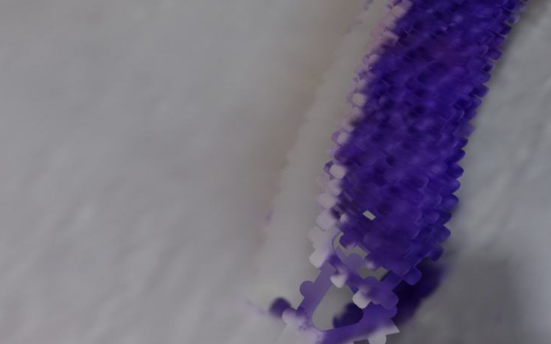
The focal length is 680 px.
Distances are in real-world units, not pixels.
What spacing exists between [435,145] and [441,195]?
2.3 centimetres

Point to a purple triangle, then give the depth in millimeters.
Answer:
(303, 327), 309 millimeters

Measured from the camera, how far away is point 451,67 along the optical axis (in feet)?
1.029

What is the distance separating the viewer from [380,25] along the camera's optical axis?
0.334m

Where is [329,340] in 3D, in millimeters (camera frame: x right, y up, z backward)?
(24, -76, -304)

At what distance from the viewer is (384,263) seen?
0.285 m

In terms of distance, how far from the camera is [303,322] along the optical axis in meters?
0.310

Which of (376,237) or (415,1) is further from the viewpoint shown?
(415,1)

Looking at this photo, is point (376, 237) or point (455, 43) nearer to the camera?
point (376, 237)

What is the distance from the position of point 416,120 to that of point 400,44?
1.80 inches

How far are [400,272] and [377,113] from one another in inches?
2.92

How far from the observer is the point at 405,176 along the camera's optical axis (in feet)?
0.976

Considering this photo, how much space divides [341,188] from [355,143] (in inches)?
0.94

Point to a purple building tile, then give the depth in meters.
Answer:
(422, 251), 0.293 meters

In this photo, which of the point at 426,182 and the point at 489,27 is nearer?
the point at 426,182

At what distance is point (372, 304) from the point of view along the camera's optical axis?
0.305m

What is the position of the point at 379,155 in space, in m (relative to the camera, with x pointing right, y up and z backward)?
(0.047, 0.007, -0.305)

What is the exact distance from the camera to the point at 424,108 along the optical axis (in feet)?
1.002

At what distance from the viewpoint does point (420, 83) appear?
12.33 inches
